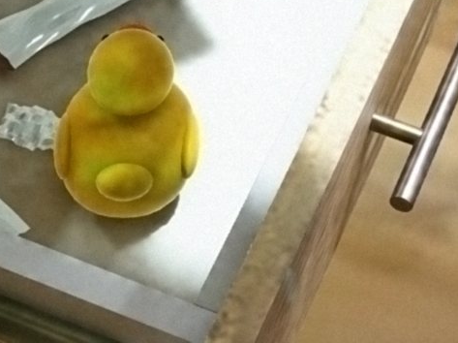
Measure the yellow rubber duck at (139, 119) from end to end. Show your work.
Real span ≈ 7.7 cm
Edge pixels: (94, 212), (171, 55)
Span in pixels = √((171 − 94)² + (212 − 55)²) = 175 px
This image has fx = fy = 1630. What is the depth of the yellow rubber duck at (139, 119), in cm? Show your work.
Depth = focal length × real span ÷ span in pixels = 1630 × 7.7 ÷ 175 = 71.7 cm
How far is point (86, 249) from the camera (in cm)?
73.6
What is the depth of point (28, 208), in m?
0.75
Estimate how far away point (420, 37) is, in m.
0.81
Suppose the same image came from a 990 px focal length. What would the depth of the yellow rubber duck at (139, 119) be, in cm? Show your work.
Depth = focal length × real span ÷ span in pixels = 990 × 7.7 ÷ 175 = 43.6 cm
